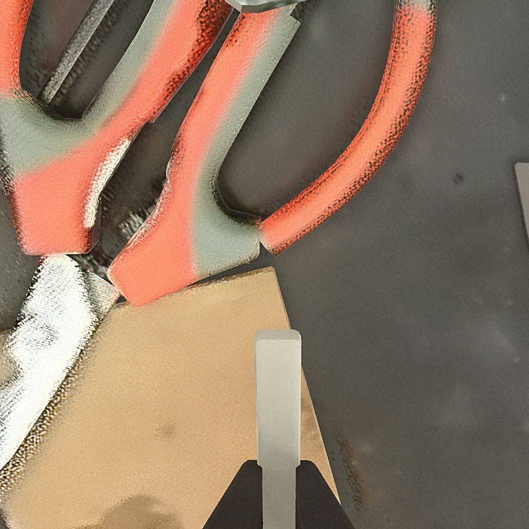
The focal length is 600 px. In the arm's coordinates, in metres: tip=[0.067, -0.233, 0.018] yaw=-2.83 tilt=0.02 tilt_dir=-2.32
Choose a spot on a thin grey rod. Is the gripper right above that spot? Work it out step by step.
Thin grey rod: pixel (63, 58)
Going straight down, the gripper lands at: (275, 335)
Offset right in the picture ~ -0.046 m
Offset up in the picture ~ 0.069 m
Picture right, in the arm's axes = (cos(yaw), sin(yaw)) = (cos(-2.83), sin(-2.83)) = (-0.952, -0.307)
Picture up, in the arm's axes = (-sin(yaw), cos(yaw)) = (0.307, -0.952)
Move = offset right * picture right + offset up * picture up = -0.046 * (-0.952, -0.307) + 0.069 * (0.307, -0.952) = (0.065, -0.052) m
Target = tip + move = (0.067, -0.233) + (0.065, -0.052) = (0.132, -0.285) m
Length of the move = sqrt(0.065**2 + (-0.052)**2) = 0.083 m
Lined up (within 0.02 m)? 0.083 >= 0.02, so no
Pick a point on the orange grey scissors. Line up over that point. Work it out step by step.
Orange grey scissors: pixel (44, 167)
Going straight down, the gripper lands at: (275, 335)
Offset right in the picture ~ -0.052 m
Offset up in the picture ~ 0.046 m
Picture right, in the arm's axes = (cos(yaw), sin(yaw)) = (cos(-2.83), sin(-2.83)) = (-0.952, -0.307)
Picture up, in the arm's axes = (-sin(yaw), cos(yaw)) = (0.307, -0.952)
Move = offset right * picture right + offset up * picture up = -0.052 * (-0.952, -0.307) + 0.046 * (0.307, -0.952) = (0.064, -0.028) m
Target = tip + move = (0.067, -0.233) + (0.064, -0.028) = (0.131, -0.261) m
Length of the move = sqrt(0.064**2 + (-0.028)**2) = 0.070 m
Already lined up (within 0.02 m)? 0.070 >= 0.02, so no
